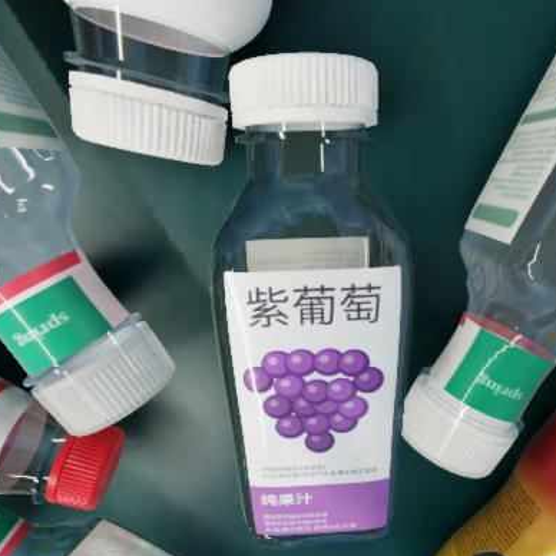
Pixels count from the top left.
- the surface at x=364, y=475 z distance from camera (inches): 5.0
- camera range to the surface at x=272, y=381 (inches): 4.7
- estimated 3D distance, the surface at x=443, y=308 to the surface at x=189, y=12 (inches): 4.9
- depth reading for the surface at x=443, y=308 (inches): 6.8
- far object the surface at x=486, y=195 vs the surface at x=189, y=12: surface at x=486, y=195
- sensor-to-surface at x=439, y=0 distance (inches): 6.1
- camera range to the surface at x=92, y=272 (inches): 5.9
